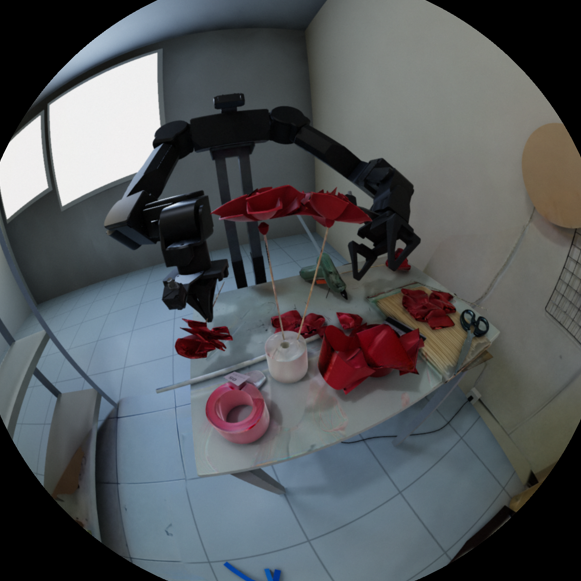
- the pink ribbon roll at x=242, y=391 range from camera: 0.25 metres
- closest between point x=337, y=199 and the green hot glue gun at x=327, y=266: point x=337, y=199
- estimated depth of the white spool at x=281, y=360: 0.28 metres
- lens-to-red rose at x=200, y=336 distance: 0.28 metres
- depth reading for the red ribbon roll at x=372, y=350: 0.25 metres
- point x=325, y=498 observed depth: 0.57 metres
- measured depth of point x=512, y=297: 0.56 metres
